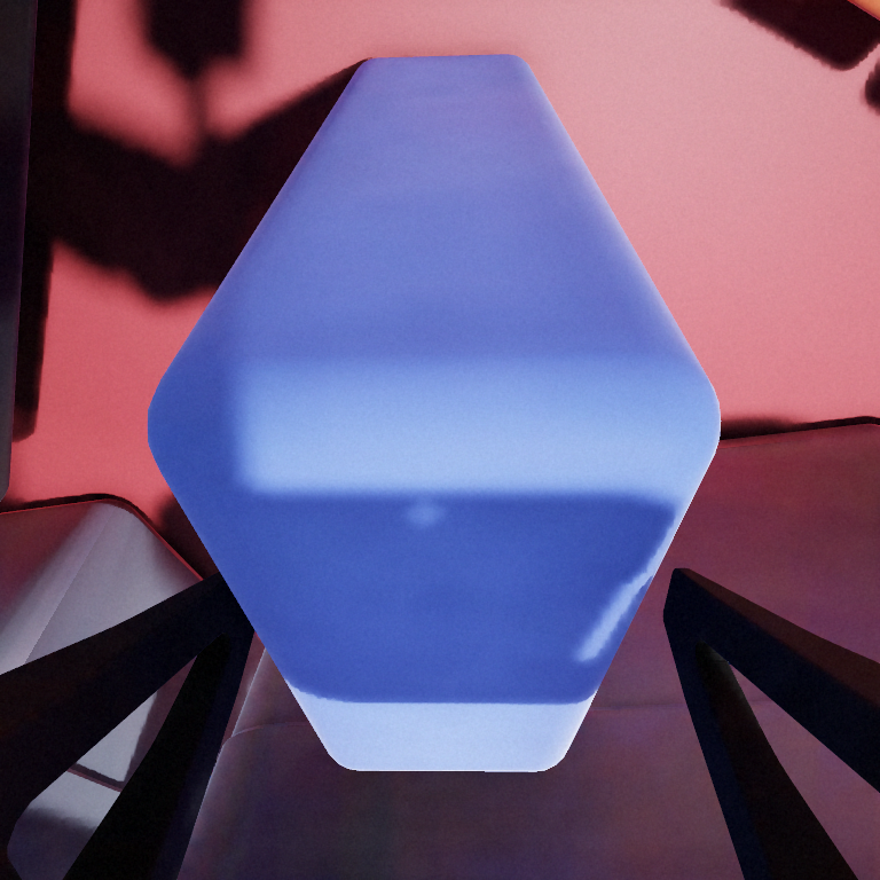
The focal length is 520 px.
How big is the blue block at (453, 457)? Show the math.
Physical span: about 12.3 cm
Edge pixels: (290, 174), (592, 700)
Apparent span = sqrt((592 - 290)^2 + (700 - 174)^2) = 607 px
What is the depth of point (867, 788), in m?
0.194
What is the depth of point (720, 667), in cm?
9.8
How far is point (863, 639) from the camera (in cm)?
23.9
